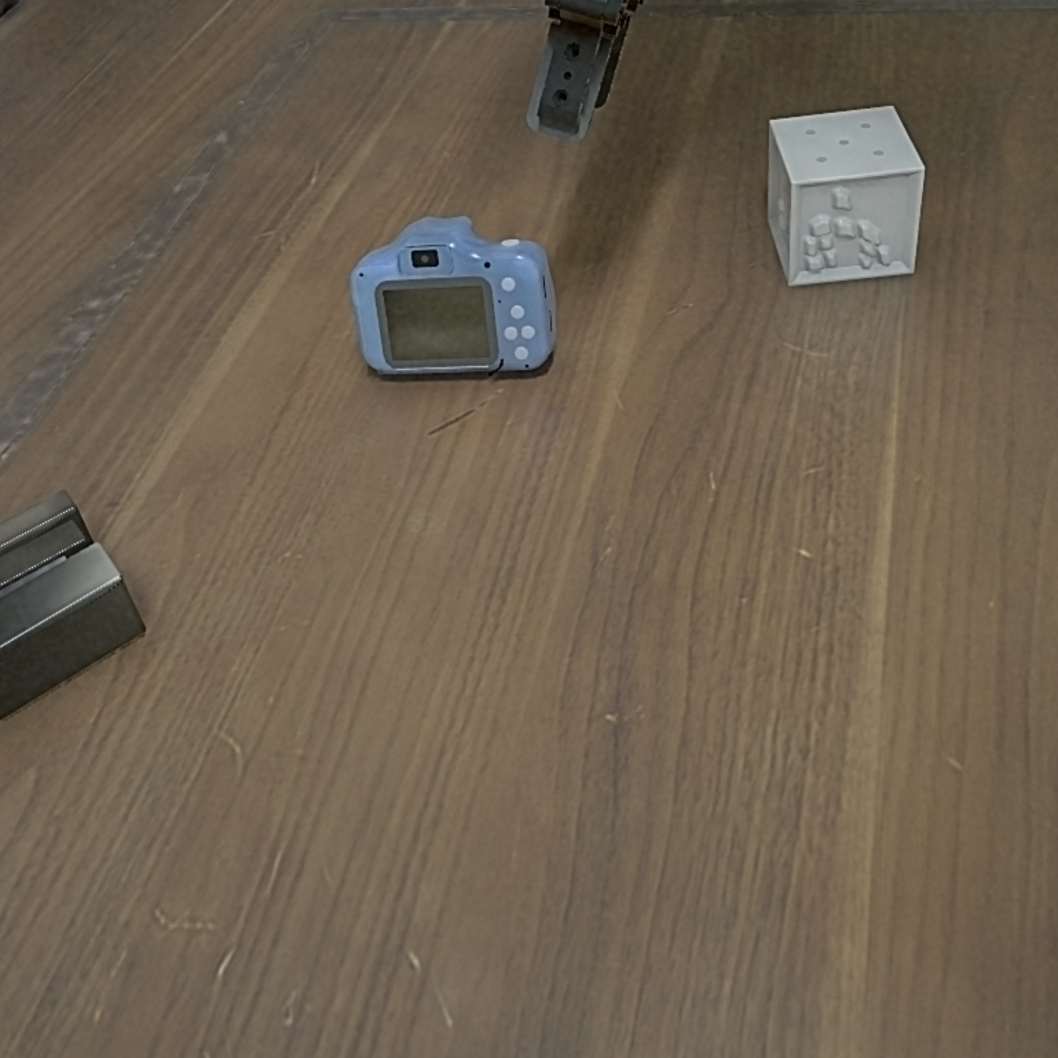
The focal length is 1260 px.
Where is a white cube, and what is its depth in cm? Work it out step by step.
Position in the image: (856, 226)
Edge pixels: (837, 113), (855, 279)
Apparent span = √((855 - 837)² + (279 - 113)²) = 167 px
True span ≈ 7.3 cm
Depth = focal length · true span / apparent span = 1260 · 7.3 / 167 = 55.1 cm
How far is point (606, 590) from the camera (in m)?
0.433
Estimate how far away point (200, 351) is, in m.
0.572
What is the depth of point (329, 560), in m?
0.462
